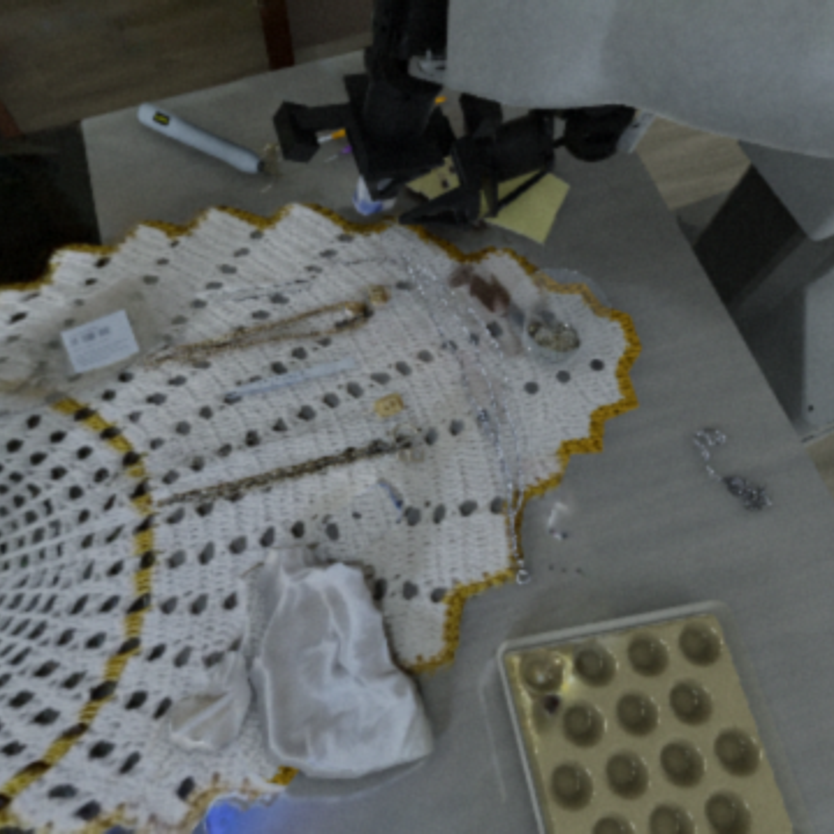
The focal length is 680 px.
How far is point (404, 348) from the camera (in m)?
0.721
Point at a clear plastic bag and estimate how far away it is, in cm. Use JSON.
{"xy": [68, 355], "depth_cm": 73.2}
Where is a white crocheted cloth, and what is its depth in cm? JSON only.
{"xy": [462, 545], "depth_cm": 64.5}
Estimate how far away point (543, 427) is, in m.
0.683
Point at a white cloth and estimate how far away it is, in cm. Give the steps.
Location: (337, 693)
Opposite edges: (294, 766), (337, 563)
Size in the image = √((337 − 294)² + (766 − 563)²) = 208 px
Physical size ≈ 17.2 cm
Distance = focal length × physical size ÷ size in the image = 680 × 17.2 ÷ 208 = 56.2 cm
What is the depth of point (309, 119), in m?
0.567
